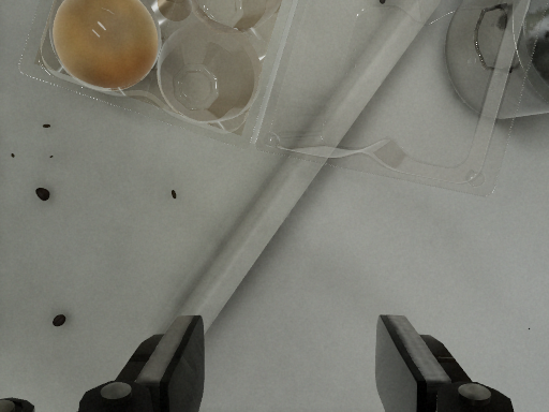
- Give me the range from the camera to point [184, 401].
A. 21.0 cm
B. 10.1 cm
C. 4.9 cm
D. 43.6 cm
- B.
- Point [174, 248] nearer to the lens than point [386, 407]?
A. Yes
B. No
- B.
- Report the depth value at point [547, 14].
A. 55.8 cm
B. 26.6 cm
- B.
- Point [535, 361] — depth?
A. 20.6 cm
B. 11.6 cm
C. 6.6 cm
D. 36.4 cm
- D.
- I want to know how far point [65, 232] is from the camera.
A. 25.5 cm
B. 53.9 cm
- A.
- Where along the depth axis is point [268, 255], counting from the camera?
A. 10.9 cm
B. 17.9 cm
C. 6.6 cm
D. 29.5 cm
- D.
